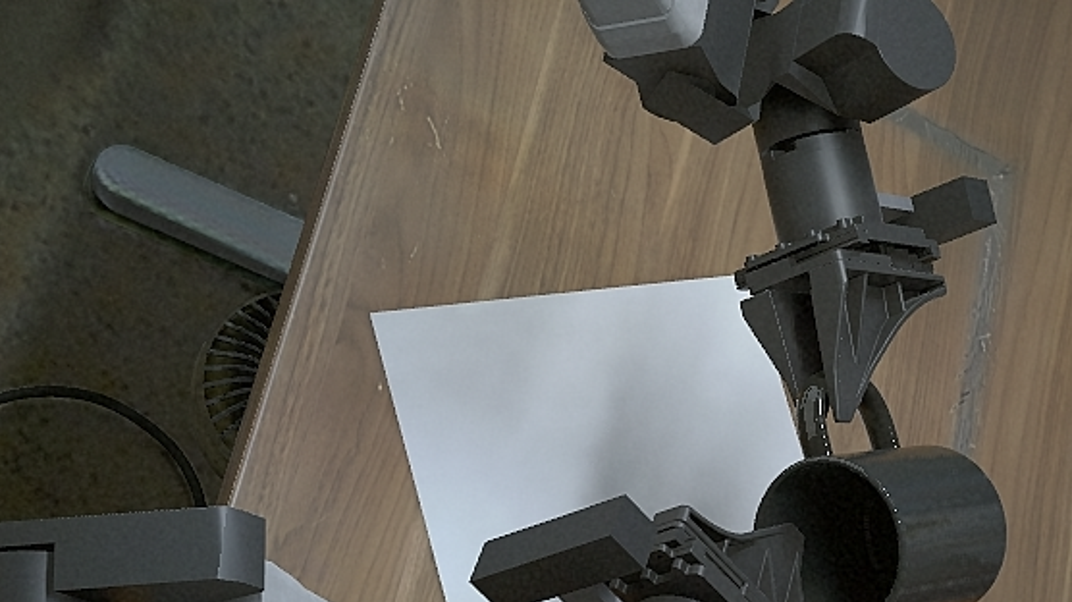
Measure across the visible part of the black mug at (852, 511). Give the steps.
True span ≈ 13.3 cm
Edge pixels: (771, 482), (1002, 566)
Apparent span = √((1002 − 771)² + (566 − 482)²) = 246 px
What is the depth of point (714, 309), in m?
1.707
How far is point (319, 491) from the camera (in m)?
1.519
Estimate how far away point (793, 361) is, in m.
1.383
